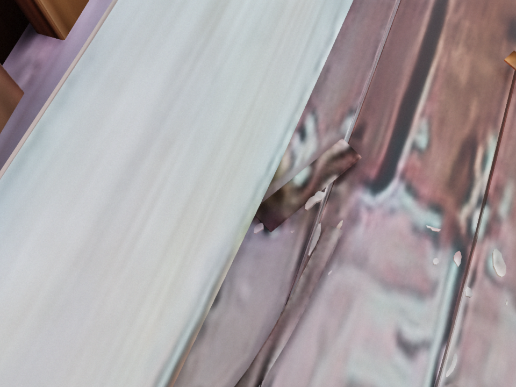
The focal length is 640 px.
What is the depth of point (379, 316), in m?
0.34
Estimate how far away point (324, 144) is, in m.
0.38
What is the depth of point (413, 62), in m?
0.41
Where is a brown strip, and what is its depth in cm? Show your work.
Pixel: (315, 174)
Edge pixels: (261, 221), (351, 147)
Span in the image = sqrt((351 - 261)^2 + (221 - 147)^2) = 117 px
True span: about 6.9 cm
Distance = focal length * true span / span in the image = 640 * 6.9 / 117 = 37.7 cm
